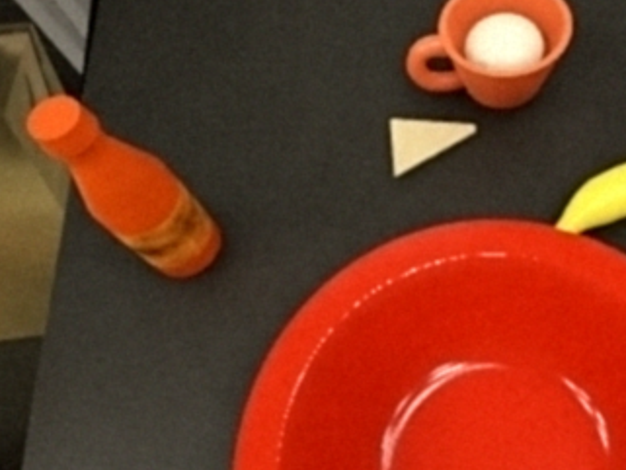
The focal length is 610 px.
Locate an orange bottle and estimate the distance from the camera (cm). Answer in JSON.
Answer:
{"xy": [166, 238], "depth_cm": 27.5}

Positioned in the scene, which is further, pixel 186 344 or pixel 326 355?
pixel 186 344

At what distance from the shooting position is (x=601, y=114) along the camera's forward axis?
0.29 meters

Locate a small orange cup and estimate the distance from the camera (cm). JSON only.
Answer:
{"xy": [467, 8], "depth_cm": 29.8}

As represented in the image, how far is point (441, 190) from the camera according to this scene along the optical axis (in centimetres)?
29.6

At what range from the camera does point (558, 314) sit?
0.23 meters

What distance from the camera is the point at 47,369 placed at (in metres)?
0.31

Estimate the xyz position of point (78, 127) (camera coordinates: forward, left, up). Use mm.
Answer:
(226, 77, 36)

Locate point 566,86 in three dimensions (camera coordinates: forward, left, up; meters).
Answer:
(0.304, -0.134, 0.079)

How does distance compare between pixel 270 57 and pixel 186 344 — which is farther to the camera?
pixel 270 57

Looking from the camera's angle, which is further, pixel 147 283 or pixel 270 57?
pixel 270 57

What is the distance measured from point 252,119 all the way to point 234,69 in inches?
1.54

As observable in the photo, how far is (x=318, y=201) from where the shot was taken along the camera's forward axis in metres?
0.31

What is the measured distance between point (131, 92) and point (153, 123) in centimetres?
2.8

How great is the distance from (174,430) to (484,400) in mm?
135

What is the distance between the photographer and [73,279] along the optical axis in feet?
1.07

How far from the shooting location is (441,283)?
0.23 meters

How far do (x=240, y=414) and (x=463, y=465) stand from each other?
0.10 meters

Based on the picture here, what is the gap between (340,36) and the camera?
357 mm
